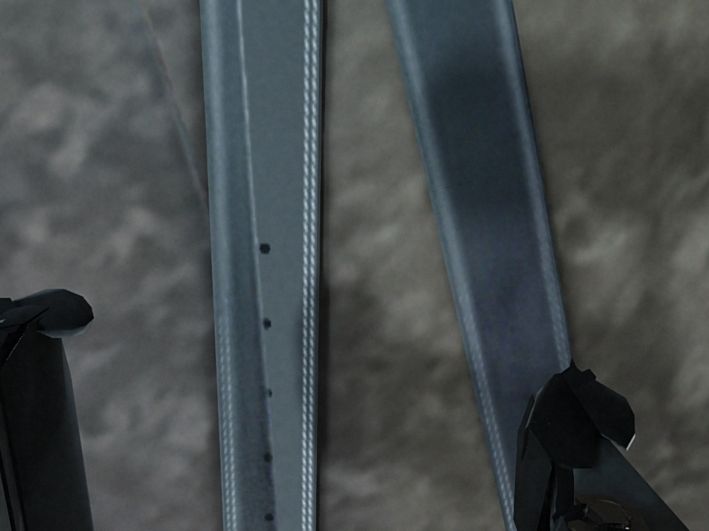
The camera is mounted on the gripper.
Prompt: is the spot at <495, 530> closer than 11 centimeters to the camera
[A] Yes [B] No
Response: [B] No

Prompt: Between the spot at <474, 431> and the spot at <14, 437>, how far is it?
[A] 9.9 centimeters [B] 17.4 centimeters [C] 5.6 centimeters [D] 3.2 centimeters
Response: [B] 17.4 centimeters

Prompt: Given 50 centimeters, is the spot at <482, 530> nearer the camera than that?
[A] No [B] Yes
Response: [B] Yes

Prompt: Quick one: the spot at <14, 437> or the spot at <579, 379>, which is farther out from the camera?
[A] the spot at <579, 379> [B] the spot at <14, 437>
Response: [A] the spot at <579, 379>

Prompt: I wonder if the spot at <191, 72> is further away from the camera than the spot at <474, 431>.
[A] No [B] Yes
Response: [A] No

Prompt: What's the distance from my viewpoint to the spot at <478, 446>?
[A] 23.4 centimeters [B] 39.6 centimeters
Response: [A] 23.4 centimeters

Prompt: I want to know how far the spot at <478, 446> is from the spot at <191, 72>.
[A] 8.2 centimeters [B] 15.8 centimeters
Response: [B] 15.8 centimeters

